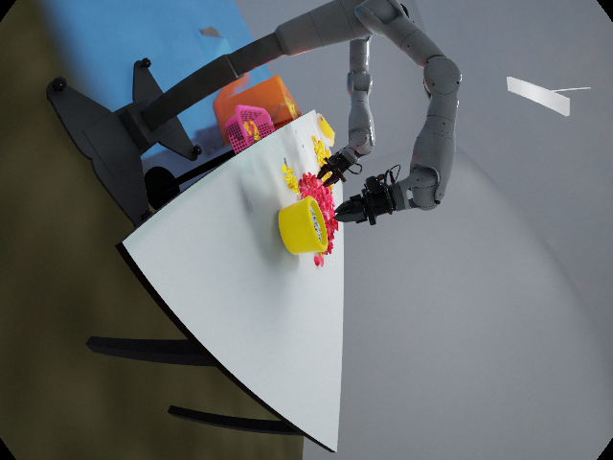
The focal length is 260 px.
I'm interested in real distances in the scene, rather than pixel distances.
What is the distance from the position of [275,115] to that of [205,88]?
1100mm

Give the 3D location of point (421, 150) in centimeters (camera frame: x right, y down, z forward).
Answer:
(29.4, -20.1, 58.4)

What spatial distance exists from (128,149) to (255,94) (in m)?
1.315

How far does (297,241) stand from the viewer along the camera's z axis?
0.646 meters

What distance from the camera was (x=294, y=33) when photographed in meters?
0.701

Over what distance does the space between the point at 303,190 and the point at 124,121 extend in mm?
883

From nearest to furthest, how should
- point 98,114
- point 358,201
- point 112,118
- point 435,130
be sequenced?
point 435,130, point 358,201, point 98,114, point 112,118

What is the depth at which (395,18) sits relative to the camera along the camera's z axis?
532mm

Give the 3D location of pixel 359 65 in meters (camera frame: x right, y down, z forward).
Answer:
(0.235, -0.727, 0.952)

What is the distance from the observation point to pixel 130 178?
2.980 ft

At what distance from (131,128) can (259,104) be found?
120.7cm

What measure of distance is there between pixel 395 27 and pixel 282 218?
2.051 ft

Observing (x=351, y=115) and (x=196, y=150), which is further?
(x=196, y=150)

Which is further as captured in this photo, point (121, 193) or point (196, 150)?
point (196, 150)

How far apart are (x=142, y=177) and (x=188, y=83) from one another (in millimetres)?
464

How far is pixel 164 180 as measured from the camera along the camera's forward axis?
1.169 m

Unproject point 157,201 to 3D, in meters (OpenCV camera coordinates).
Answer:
(-0.728, -0.138, 1.097)

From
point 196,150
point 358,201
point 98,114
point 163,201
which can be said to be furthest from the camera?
point 196,150

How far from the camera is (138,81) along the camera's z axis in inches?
38.98

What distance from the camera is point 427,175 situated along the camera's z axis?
0.581m

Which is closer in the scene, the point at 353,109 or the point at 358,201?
the point at 358,201

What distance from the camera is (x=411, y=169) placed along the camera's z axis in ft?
2.077

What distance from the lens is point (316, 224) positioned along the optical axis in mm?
711
